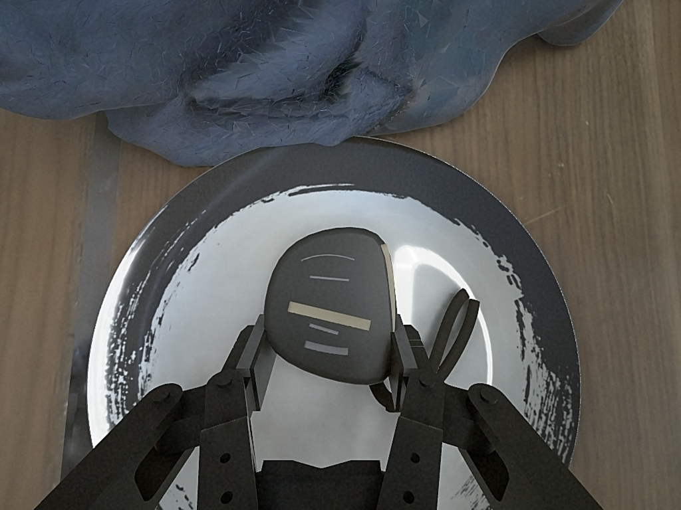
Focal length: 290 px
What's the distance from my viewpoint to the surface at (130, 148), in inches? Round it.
7 inches
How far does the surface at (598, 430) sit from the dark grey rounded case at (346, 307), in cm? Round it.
17 centimeters
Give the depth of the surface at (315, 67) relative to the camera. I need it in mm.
134 millimeters
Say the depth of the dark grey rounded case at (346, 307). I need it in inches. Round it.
5 inches
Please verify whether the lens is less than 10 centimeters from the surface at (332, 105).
nope
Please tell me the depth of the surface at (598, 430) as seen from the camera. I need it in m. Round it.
0.17 meters
